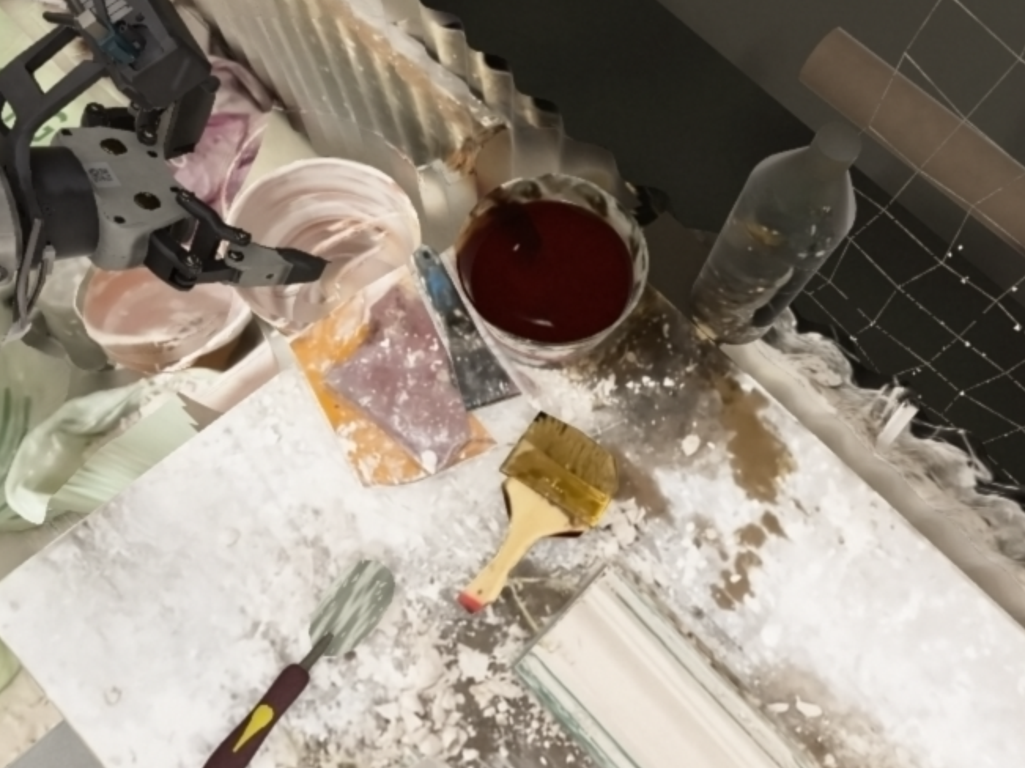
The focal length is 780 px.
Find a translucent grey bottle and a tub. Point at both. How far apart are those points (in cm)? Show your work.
Translucent grey bottle: pixel (762, 235), depth: about 59.9 cm
Tub: pixel (569, 241), depth: about 76.3 cm
Gap in the image plane: about 15.4 cm
Depth gap = 76.3 - 59.9 = 16.4 cm
Total distance = sqrt(gap in the image plane^2 + depth gap^2) = sqrt(15.4^2 + 16.4^2) = 22.5 cm
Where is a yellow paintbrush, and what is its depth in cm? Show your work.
Position in the image: (570, 490)
Edge pixels: (469, 613), (587, 435)
Size in the image = sqrt((587 - 469)^2 + (613 - 435)^2) = 214 px
True size: about 18.7 cm
Depth = focal length * true size / size in the image = 780 * 18.7 / 214 = 68.2 cm
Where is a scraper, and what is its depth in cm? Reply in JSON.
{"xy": [344, 627], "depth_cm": 65.7}
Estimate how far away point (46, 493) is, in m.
1.03
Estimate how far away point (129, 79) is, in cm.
34.5
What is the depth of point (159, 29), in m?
0.34
